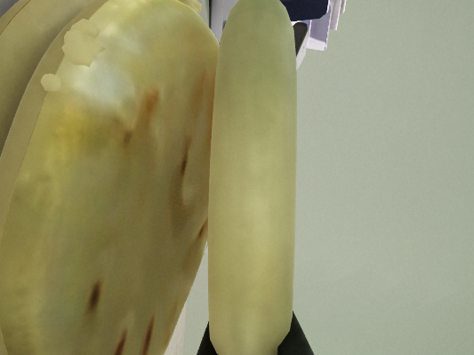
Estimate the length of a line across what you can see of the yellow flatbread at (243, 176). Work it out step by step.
True size ≈ 1.5 cm
Opposite edges: (209, 176), (295, 177)
Size in pixels = sqrt((295 - 209)^2 + (177 - 176)^2) = 86 px
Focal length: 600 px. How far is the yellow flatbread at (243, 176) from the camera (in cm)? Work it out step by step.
Distance = focal length * true size / size in pixels = 600 * 1.5 / 86 = 10.5 cm
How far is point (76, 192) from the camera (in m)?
0.10
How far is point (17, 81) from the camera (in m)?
0.12
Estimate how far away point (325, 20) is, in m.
0.52
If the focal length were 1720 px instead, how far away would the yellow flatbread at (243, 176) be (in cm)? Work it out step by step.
Distance = focal length * true size / size in pixels = 1720 * 1.5 / 86 = 30.0 cm
